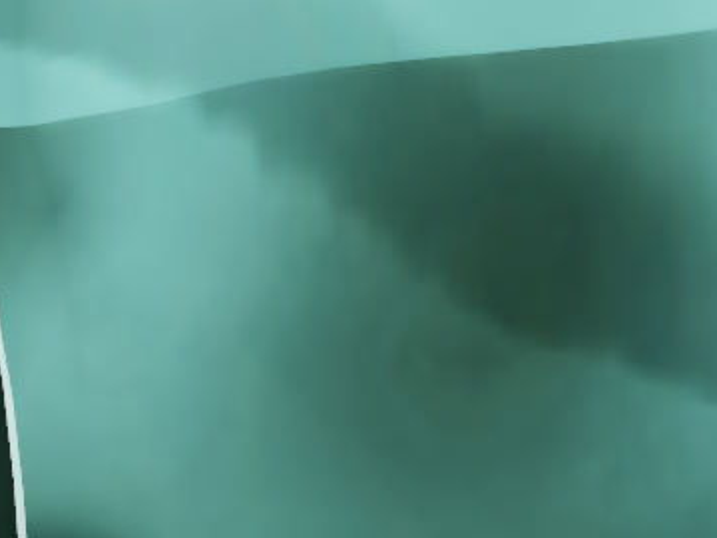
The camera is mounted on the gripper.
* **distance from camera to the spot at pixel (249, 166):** 7.8 cm
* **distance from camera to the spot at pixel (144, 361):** 8.3 cm
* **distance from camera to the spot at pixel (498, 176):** 7.6 cm
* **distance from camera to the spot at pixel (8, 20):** 8.5 cm
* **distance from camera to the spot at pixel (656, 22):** 7.4 cm
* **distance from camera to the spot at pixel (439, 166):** 7.6 cm
